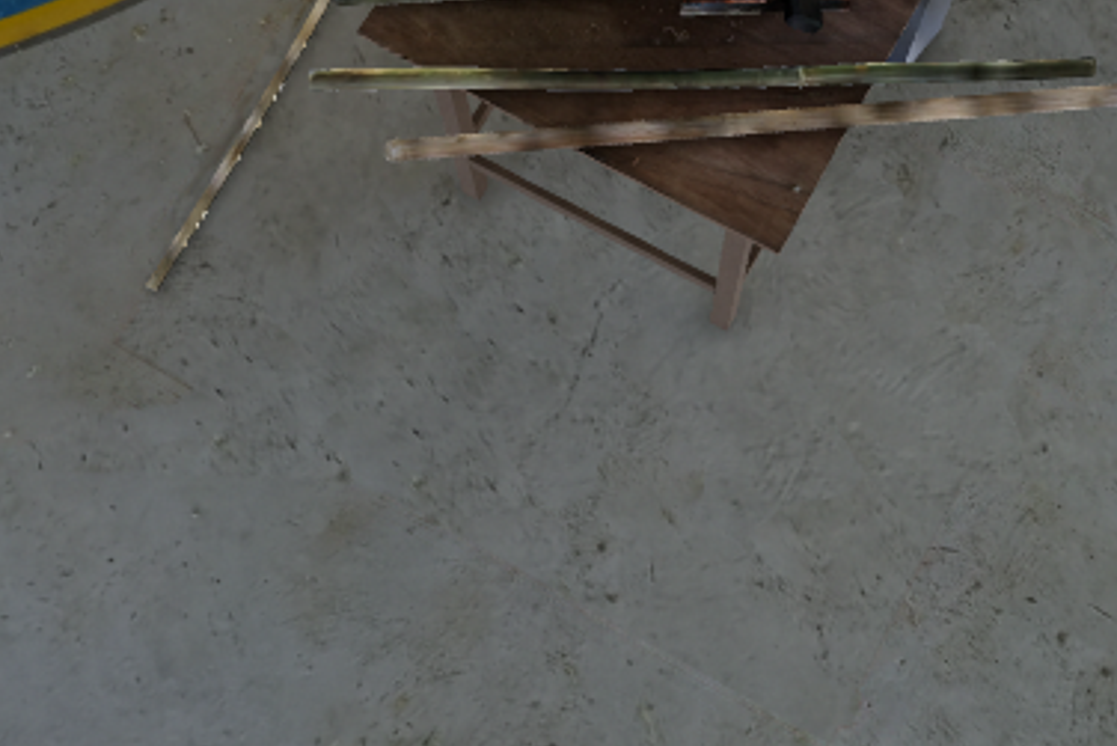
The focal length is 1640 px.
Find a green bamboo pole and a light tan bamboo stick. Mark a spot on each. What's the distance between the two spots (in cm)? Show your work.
Green bamboo pole: pixel (761, 78), depth ≈ 256.8 cm
Light tan bamboo stick: pixel (548, 141), depth ≈ 255.6 cm
Offset across the image ≈ 34.9 cm
Depth offset = 256.8 - 255.6 = 1.2 cm
Straight-line distance = √(offset across the image² + depth offset²) = √(34.9² + 1.2²) = 34.9 cm
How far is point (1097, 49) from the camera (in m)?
3.417
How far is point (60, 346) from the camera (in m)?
3.373
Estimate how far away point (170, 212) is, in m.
3.428
